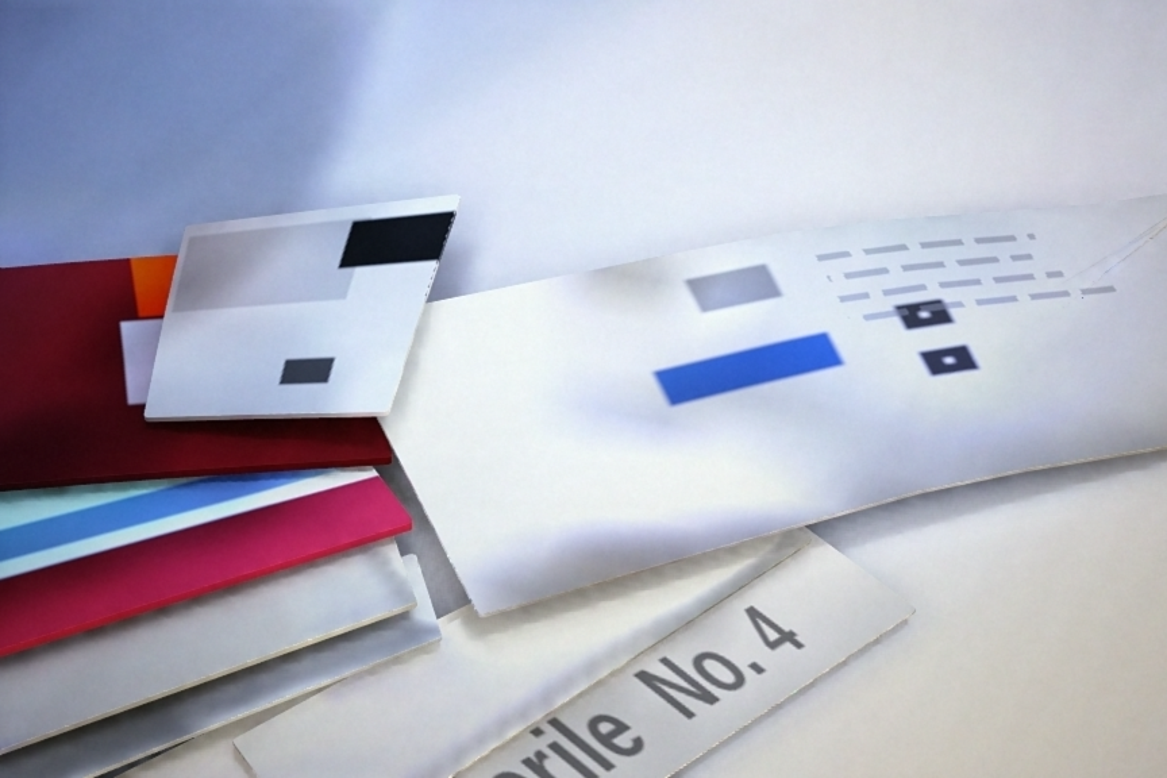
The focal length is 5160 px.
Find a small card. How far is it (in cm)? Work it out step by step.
Pixel: (227, 354)
Edge pixels: (164, 311), (423, 305)
Size in the image = sqrt((423 - 164)^2 + (311 - 305)^2) = 259 px
Physical size ≈ 3.9 cm
Distance from the camera = focal length * physical size / size in the image = 5160 * 3.9 / 259 = 77.7 cm
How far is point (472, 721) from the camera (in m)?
0.715
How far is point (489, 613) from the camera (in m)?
0.723
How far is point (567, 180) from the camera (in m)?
0.800
